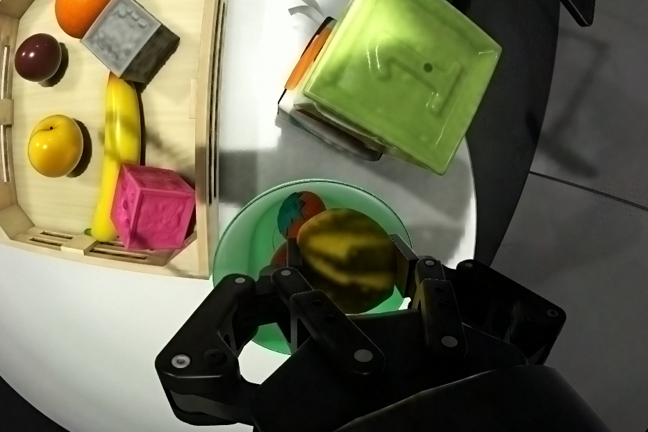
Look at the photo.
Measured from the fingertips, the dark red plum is 12in away.
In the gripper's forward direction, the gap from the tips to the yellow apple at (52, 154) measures 2in.
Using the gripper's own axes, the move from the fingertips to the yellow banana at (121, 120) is 7in left, 3in up and 3in forward.
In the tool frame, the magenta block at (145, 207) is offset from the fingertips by 5in left, 0in up and 2in forward.
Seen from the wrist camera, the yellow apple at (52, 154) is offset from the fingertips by 9in left.
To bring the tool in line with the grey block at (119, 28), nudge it left.
